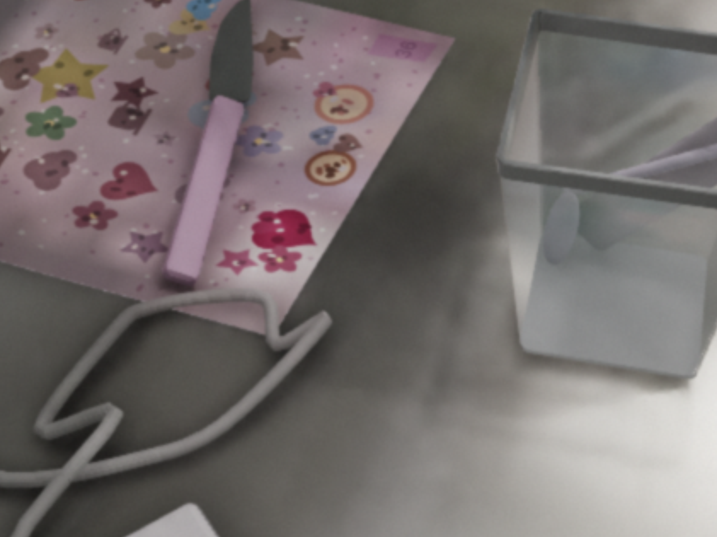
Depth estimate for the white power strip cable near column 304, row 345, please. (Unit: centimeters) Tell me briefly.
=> Depth: 55.4 cm.
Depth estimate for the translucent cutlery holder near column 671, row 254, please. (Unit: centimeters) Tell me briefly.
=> 49.1 cm.
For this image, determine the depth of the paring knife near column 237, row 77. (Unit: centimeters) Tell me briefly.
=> Around 66.8 cm.
